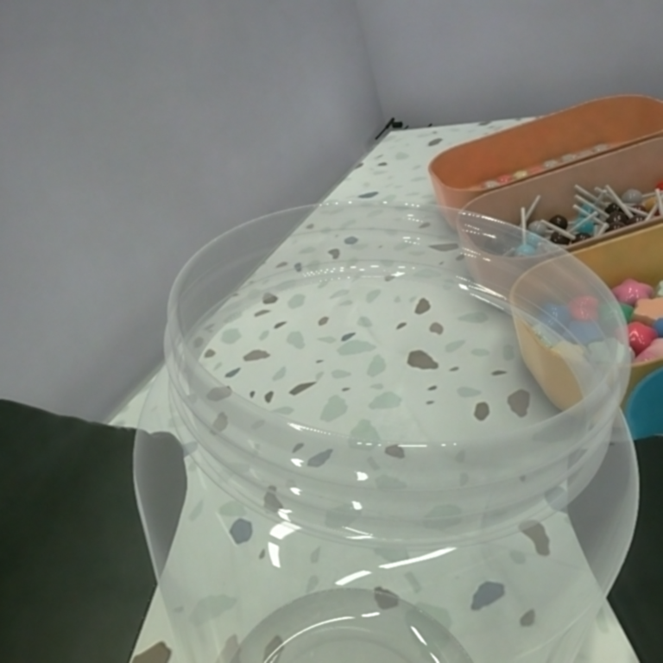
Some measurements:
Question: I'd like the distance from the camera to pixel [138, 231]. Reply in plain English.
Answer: The distance from the camera to pixel [138, 231] is 46.8 cm.

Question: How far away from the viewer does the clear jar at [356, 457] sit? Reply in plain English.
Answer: In this image, the depth of the clear jar at [356, 457] is roughly 5.4 cm.

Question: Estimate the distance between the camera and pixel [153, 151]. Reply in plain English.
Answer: The camera is separated from pixel [153, 151] by 47.4 cm.

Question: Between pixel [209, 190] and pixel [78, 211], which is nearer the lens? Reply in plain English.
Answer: Looking at pixel [78, 211] and pixel [209, 190], the camera sits closer to pixel [78, 211].

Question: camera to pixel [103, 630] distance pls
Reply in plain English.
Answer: Along the camera's viewing axis, pixel [103, 630] is 7.3 cm out.

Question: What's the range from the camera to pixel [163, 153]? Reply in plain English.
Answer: In camera coordinates, pixel [163, 153] has a depth of 48.3 cm.

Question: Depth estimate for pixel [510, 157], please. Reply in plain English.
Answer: The camera's distance to pixel [510, 157] comes out to 52.8 cm.

